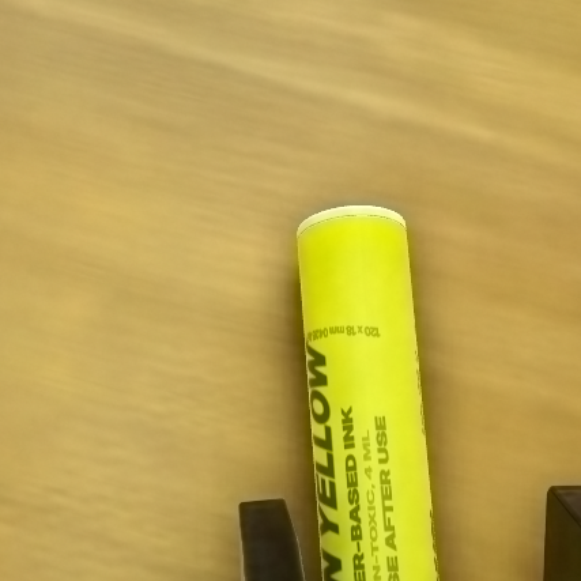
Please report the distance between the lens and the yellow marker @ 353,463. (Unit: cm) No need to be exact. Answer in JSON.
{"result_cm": 16}
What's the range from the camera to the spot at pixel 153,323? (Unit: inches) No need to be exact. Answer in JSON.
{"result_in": 7}
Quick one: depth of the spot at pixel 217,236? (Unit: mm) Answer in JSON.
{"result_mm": 194}
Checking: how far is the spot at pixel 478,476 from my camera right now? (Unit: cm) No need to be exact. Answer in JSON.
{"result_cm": 18}
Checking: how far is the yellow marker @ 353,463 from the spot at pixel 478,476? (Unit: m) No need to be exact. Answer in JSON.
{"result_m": 0.03}
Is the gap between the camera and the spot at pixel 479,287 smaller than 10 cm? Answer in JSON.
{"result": false}
